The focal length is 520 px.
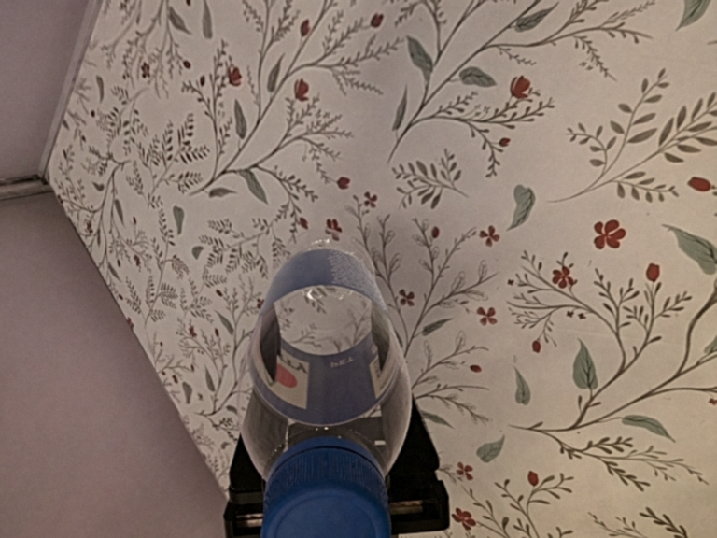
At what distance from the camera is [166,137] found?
50.2cm

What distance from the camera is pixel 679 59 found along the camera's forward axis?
0.783 feet

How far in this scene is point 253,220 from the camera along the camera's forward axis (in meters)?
0.46

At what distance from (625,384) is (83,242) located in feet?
2.15

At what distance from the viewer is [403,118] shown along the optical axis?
336 millimetres

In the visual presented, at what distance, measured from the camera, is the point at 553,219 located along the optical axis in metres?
0.30

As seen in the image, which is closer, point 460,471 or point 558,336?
point 558,336

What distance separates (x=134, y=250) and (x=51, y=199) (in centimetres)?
23.3

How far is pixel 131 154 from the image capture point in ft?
1.81

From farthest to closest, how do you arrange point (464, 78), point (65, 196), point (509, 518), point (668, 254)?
point (65, 196) > point (509, 518) > point (464, 78) > point (668, 254)

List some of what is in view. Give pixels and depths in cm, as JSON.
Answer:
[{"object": "clear bottle", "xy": [303, 367], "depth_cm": 14.9}]

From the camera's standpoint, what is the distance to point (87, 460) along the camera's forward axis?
61.8cm

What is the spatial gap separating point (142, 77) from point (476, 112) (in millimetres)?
350

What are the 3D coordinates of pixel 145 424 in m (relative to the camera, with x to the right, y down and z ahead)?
(-0.279, 0.203, 0.675)

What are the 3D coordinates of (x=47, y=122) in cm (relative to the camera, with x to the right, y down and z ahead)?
(-39.1, -18.3, 64.8)

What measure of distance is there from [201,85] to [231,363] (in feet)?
0.92

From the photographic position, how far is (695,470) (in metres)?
0.29

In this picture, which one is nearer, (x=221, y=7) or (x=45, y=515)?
(x=221, y=7)
